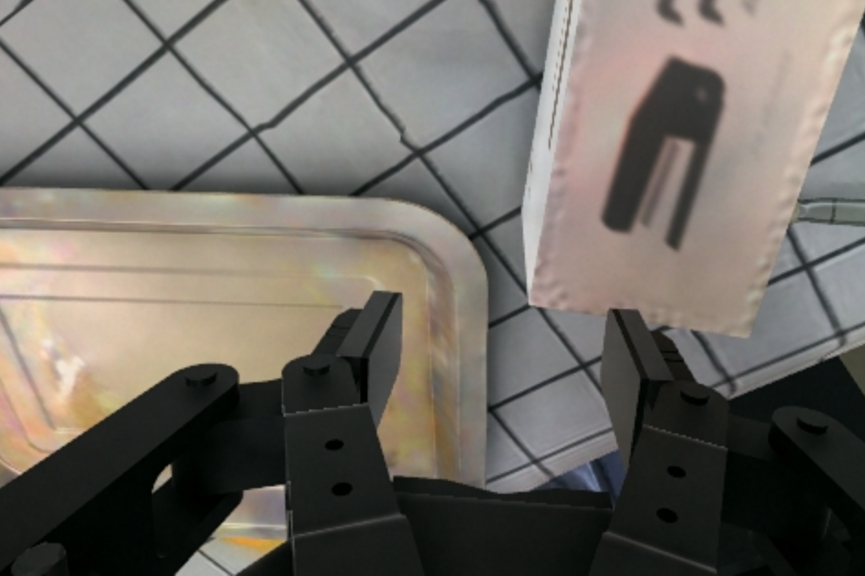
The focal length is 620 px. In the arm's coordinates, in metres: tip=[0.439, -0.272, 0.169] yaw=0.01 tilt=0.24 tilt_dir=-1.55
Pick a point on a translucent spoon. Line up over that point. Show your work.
Translucent spoon: at (827, 211)
Spot straight below the gripper: (508, 193)
Error right in the image ≈ 0.107 m
Error up in the image ≈ 0.009 m, ignoring height (the point only appears below the landing spot because of the viewpoint)
Image right, in the arm's axes = (cos(yaw), sin(yaw)) = (cos(0.01), sin(0.01)) = (1.000, 0.010)
Image up, in the arm's axes = (-sin(yaw), cos(yaw)) = (-0.010, 1.000)
Move = error right · image right + error up · image up = 0.107 · (1.000, 0.010) + 0.009 · (-0.010, 1.000) = (0.107, 0.010) m
Target = tip + move = (0.439, -0.272) + (0.107, 0.010) = (0.546, -0.262) m
Length of the move = √(0.107² + 0.010²) = 0.107 m
Lined up before moving (within 0.02 m)? 0.107 ≥ 0.02, so no
